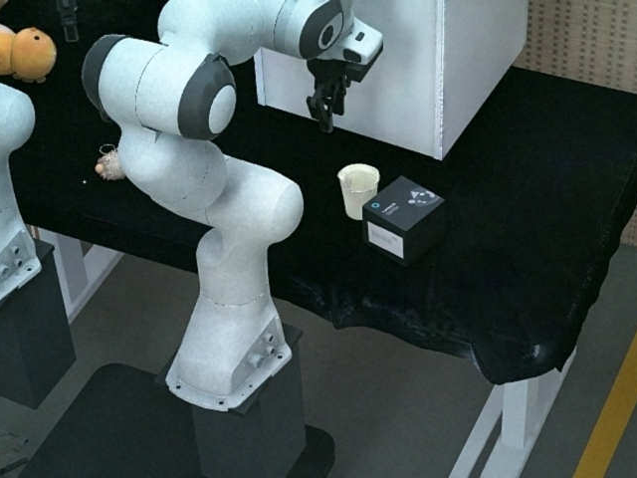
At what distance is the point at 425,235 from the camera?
9.102 ft

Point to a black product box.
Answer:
(413, 219)

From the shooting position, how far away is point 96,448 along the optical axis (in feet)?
10.61

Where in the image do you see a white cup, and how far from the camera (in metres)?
(353, 190), 2.892 metres

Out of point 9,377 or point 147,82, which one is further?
point 9,377

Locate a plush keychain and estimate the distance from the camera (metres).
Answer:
[111, 162], 2.948 metres

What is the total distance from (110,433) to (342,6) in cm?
117.6

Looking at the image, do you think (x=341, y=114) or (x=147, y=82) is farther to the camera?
(x=341, y=114)

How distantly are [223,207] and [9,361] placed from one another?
2.431 ft

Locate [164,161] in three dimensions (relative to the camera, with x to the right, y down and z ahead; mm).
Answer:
(-208, -104, 2152)

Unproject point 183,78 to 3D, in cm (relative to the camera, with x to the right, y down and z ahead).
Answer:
(-17.6, -21.0, 208.1)

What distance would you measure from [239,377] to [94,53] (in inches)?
26.08

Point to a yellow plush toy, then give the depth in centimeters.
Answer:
(0, 43), 316.2 centimeters

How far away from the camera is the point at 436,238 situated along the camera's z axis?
281.0 centimetres

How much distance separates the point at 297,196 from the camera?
2.38 meters

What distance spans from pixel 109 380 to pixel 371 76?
3.110 ft

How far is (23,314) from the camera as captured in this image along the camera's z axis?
284.6 centimetres

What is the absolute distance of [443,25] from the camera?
8.831 ft

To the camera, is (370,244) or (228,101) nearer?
(228,101)

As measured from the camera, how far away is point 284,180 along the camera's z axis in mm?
2380

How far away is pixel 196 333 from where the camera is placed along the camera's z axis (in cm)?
255.9
